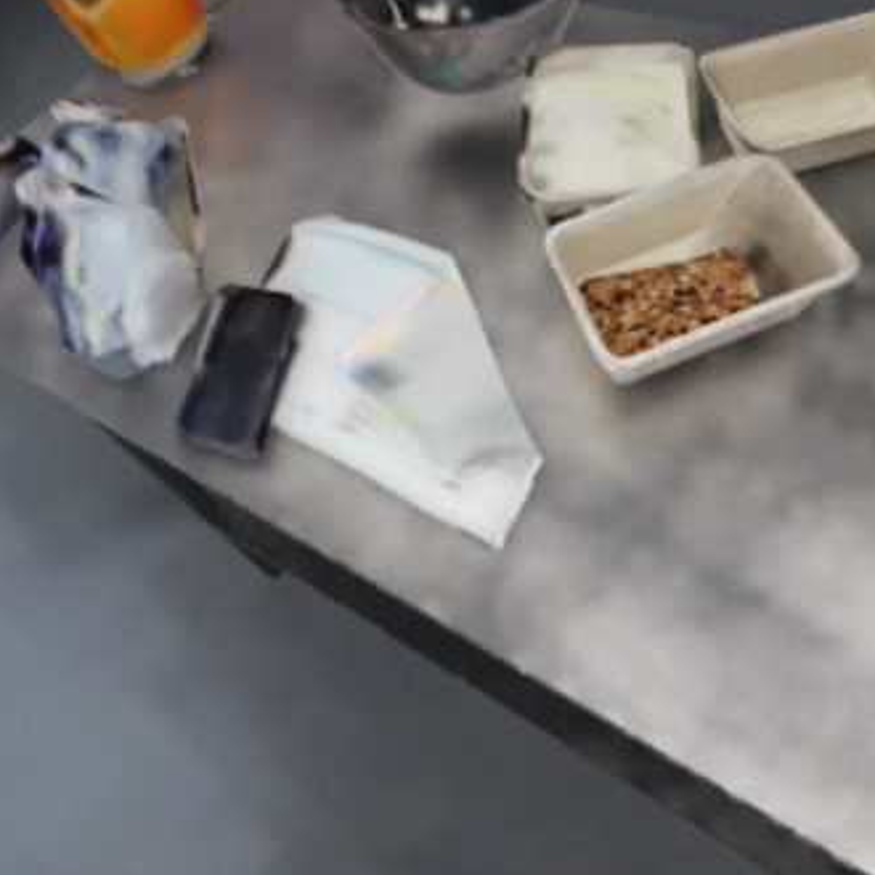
the crumpled white bag near (107, 306) long side:
202 mm
the white paper sheets near (412, 391) range from camera:
459 mm
the white food mixture near (645, 136) depth:
465 mm
